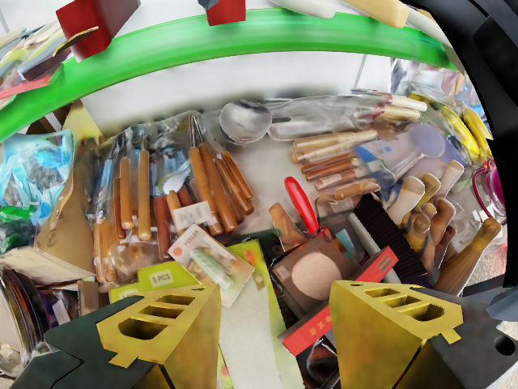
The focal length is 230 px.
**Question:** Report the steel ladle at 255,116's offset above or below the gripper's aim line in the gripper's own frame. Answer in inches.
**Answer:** The gripper's vertical error to the steel ladle at 255,116, expressed in its own frame, is 4.3 inches up.

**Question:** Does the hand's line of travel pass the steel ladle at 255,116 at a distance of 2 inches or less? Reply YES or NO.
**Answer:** NO.

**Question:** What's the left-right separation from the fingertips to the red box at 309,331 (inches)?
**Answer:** Compared with the fingertips, the red box at 309,331 sits off to the side by 2.2 inches right.

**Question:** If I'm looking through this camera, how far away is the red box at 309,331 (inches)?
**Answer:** By my estimate, the red box at 309,331 is 9.5 inches from the camera.

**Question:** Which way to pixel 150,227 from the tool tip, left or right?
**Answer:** With the gripper as reference, pixel 150,227 sits to the left.

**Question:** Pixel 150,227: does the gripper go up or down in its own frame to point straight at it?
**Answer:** In the tool frame, pointing straight at pixel 150,227 requires the gripper to move down.

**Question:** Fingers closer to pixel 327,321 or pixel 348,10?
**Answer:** Between pixel 348,10 and pixel 327,321, the closer to the fingers is pixel 327,321.

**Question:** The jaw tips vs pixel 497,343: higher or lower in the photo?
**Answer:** In the photo, the jaw tips appear higher than pixel 497,343.

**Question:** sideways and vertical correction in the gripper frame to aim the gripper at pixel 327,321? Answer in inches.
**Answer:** To line the gripper up with pixel 327,321 in its own frame, it should move 3.1 inches right and 6.1 inches down.

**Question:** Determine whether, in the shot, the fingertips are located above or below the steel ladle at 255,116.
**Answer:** The fingertips appear below the steel ladle at 255,116 in the shot.

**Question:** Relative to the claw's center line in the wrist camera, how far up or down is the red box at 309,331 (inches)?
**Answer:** The up/down move of the end effector in its own frame that lines it up with the red box at 309,331 is 6.4 inches down.

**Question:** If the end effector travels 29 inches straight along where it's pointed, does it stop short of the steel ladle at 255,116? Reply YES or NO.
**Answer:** NO.

